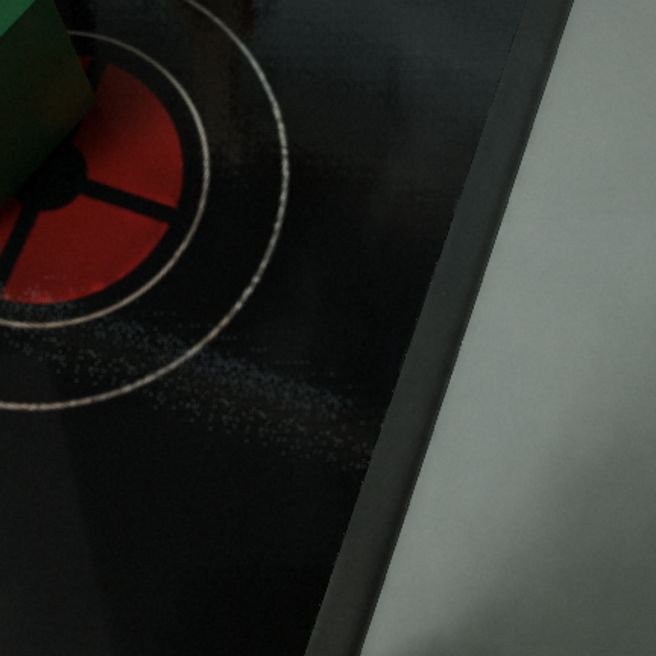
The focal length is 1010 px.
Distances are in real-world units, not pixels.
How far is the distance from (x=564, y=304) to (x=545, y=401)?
19mm

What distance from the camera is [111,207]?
7.44 inches

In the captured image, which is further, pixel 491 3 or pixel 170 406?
pixel 491 3

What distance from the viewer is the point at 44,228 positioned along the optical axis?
0.616 feet

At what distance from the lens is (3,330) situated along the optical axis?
18.2 cm

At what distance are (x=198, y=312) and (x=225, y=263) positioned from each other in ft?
0.034

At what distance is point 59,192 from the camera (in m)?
0.190

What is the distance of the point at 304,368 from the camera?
0.181 metres

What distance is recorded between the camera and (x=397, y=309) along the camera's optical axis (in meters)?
0.184

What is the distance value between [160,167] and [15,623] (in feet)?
0.281

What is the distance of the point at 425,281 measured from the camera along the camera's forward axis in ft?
0.609

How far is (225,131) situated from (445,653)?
10.3cm

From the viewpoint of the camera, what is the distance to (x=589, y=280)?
0.190m

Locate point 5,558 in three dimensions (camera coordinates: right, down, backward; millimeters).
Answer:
(-55, 39, -172)

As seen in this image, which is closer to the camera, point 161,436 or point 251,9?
point 161,436

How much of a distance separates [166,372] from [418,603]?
60 millimetres

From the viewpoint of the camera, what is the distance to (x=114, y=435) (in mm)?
178

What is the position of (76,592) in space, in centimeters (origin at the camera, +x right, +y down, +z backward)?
(-4.3, 4.5, -17.0)

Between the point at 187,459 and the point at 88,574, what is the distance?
0.084ft

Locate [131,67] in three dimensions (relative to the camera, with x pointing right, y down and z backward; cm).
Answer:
(-3.8, -5.1, -19.7)
